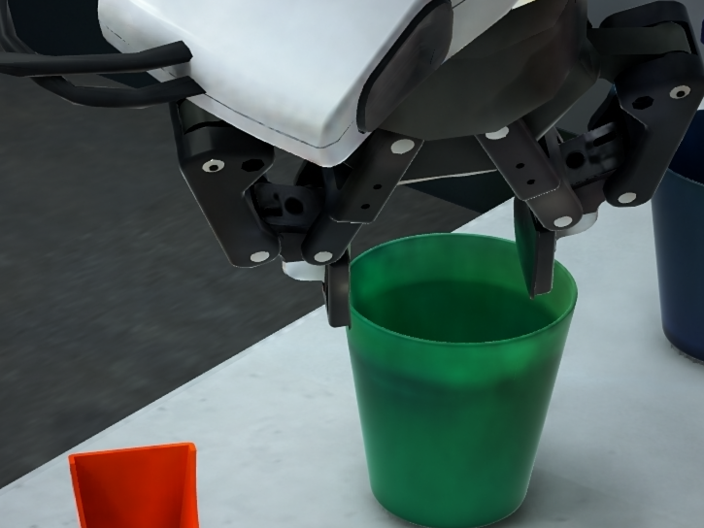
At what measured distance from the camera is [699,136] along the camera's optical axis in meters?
0.916

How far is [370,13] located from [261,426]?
1.244ft

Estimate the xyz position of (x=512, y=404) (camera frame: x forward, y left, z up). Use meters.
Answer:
(0.764, -0.052, -0.046)

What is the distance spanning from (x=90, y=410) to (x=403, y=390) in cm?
179.6

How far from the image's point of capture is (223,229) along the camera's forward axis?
0.631m

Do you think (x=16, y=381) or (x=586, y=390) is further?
(x=16, y=381)

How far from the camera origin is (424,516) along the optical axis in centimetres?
79.0

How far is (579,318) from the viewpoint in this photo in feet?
3.048

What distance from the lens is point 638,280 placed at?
0.959m

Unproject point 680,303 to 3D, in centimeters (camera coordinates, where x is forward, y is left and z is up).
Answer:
(89.1, -12.4, -1.5)

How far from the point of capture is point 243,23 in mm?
494

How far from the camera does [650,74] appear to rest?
612 millimetres

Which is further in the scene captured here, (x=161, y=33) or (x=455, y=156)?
(x=455, y=156)

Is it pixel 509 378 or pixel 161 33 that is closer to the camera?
pixel 161 33

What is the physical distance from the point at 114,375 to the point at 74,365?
0.163 feet

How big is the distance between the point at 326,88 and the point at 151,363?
2.150 metres

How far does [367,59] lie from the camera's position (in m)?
0.487
